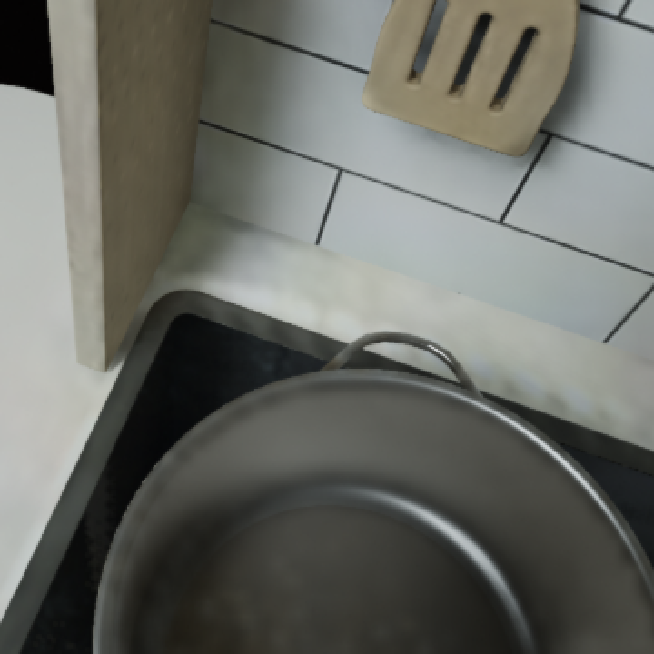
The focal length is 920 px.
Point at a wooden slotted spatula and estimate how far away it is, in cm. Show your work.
Position in the image: (538, 80)
Edges: (383, 25), (564, 85)
Span in the image = sqrt((564 - 383)^2 + (85 - 25)^2) = 191 px
Actual span: about 4.1 cm
Depth = focal length * actual span / span in the image = 920 * 4.1 / 191 = 19.7 cm
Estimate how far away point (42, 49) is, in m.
1.105
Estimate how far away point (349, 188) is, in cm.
28.0
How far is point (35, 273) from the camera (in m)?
0.287
